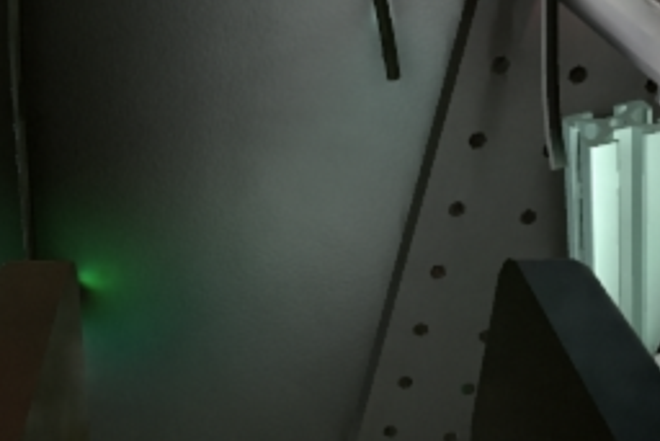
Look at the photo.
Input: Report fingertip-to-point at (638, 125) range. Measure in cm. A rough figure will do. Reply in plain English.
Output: Around 23 centimeters, I'd say.
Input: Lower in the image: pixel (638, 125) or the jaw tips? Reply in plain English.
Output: The jaw tips are lower in the image.
